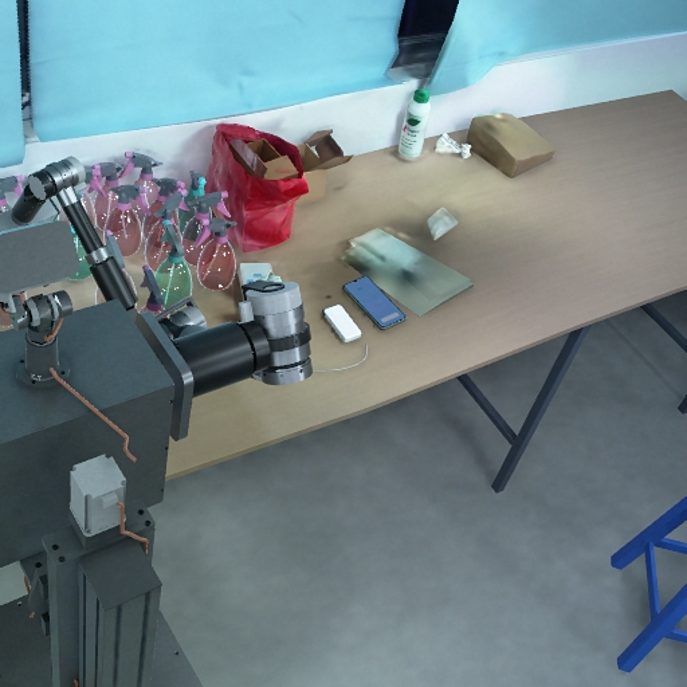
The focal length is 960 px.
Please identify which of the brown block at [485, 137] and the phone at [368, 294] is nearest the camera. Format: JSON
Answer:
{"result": "phone"}
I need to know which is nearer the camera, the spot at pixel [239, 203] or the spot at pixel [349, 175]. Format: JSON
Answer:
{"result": "spot at pixel [239, 203]"}
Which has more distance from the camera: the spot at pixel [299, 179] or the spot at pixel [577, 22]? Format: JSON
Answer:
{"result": "spot at pixel [577, 22]"}
